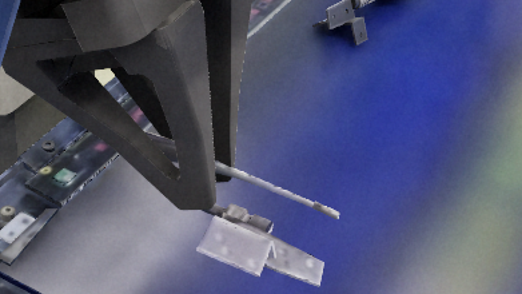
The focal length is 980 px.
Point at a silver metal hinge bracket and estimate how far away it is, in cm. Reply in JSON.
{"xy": [342, 14], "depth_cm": 49.2}
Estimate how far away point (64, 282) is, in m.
0.36
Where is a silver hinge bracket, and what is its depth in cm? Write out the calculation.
Location: (247, 243)
Opposite edges: (208, 224), (321, 272)
Size in pixels = √((321 − 208)² + (272 − 224)²) = 123 px
True size ≈ 3.9 cm
Distance from the camera = focal length × true size / size in pixels = 980 × 3.9 / 123 = 31.1 cm
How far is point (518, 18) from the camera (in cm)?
53.6
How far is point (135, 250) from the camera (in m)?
0.38
